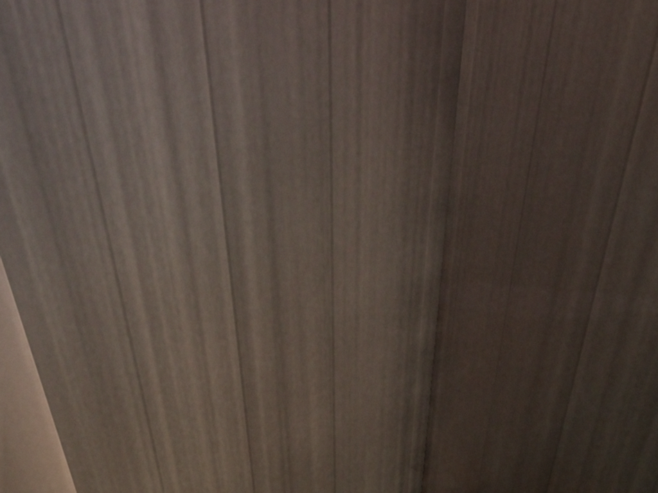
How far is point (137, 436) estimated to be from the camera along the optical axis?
1121mm

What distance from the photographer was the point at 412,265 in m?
1.121

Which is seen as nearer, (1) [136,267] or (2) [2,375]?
(2) [2,375]

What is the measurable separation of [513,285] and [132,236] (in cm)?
47.0

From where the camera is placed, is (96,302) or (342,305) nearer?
(96,302)

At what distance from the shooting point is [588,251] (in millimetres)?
786

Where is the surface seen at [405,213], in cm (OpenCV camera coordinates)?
(10.6, -4.6, 106.2)

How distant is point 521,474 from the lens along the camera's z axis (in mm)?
1036

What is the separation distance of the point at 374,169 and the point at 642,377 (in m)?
0.423

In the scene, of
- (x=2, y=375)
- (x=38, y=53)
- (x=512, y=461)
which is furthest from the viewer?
(x=512, y=461)

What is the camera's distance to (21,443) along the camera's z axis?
2.470 ft

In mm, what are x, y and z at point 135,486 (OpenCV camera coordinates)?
(-296, 369, 1178)

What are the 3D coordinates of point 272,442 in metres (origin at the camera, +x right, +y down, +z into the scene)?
(-0.090, 0.314, 1.230)

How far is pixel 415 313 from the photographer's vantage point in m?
1.179

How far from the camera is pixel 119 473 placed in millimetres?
1150

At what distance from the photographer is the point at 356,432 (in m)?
1.290

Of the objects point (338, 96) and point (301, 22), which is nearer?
point (301, 22)

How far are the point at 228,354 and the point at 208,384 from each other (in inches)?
2.33

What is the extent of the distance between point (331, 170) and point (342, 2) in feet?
0.701

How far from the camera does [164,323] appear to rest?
3.359 ft

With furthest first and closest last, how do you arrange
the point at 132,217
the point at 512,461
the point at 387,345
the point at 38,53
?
the point at 387,345 → the point at 512,461 → the point at 132,217 → the point at 38,53

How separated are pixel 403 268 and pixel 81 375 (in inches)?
18.47

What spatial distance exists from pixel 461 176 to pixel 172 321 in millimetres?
431
